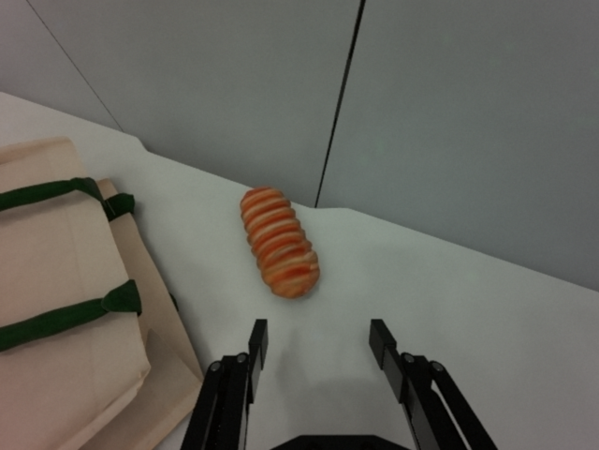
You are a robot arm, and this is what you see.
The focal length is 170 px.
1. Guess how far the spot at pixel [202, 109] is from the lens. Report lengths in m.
0.237 metres
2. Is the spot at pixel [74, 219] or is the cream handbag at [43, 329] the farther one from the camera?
The spot at pixel [74, 219]
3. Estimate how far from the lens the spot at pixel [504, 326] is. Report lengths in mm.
187 millimetres
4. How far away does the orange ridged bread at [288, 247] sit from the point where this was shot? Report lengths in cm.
18.2 centimetres
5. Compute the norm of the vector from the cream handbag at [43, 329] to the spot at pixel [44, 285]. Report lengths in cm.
5.2 centimetres
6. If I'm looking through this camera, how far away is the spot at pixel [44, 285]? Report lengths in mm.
130 millimetres
